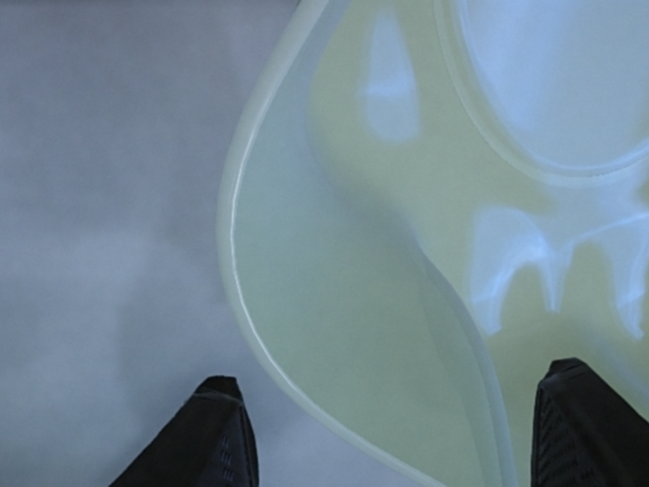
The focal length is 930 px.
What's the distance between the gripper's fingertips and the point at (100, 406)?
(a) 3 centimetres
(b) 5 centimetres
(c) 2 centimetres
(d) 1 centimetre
b
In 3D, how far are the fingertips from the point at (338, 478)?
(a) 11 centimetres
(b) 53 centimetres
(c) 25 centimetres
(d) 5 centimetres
d
